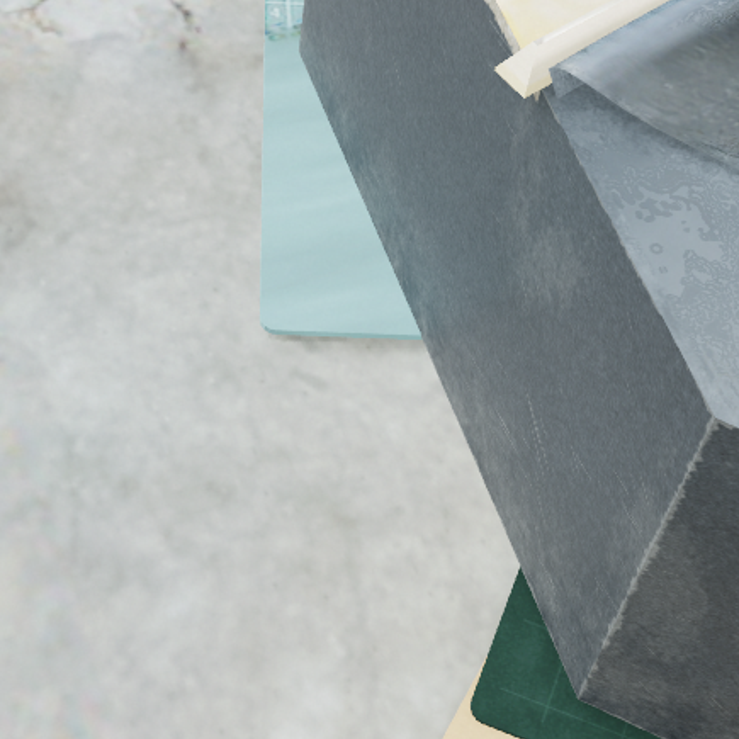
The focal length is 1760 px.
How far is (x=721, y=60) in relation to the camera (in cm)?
93.8

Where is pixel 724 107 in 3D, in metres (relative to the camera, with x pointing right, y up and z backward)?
(0.190, 0.140, -0.928)

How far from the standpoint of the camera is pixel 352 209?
1.301m

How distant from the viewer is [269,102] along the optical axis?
1350mm

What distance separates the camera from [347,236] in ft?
4.220

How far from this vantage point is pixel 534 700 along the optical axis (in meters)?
1.108

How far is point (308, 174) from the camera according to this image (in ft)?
4.315

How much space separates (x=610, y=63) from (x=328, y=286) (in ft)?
1.268

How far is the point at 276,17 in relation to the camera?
4.596 ft

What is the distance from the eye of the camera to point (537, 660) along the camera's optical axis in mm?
1123

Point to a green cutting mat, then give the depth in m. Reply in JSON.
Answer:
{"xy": [320, 197], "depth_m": 1.304}

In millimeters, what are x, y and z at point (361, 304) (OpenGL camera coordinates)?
(-6, 46, -1254)
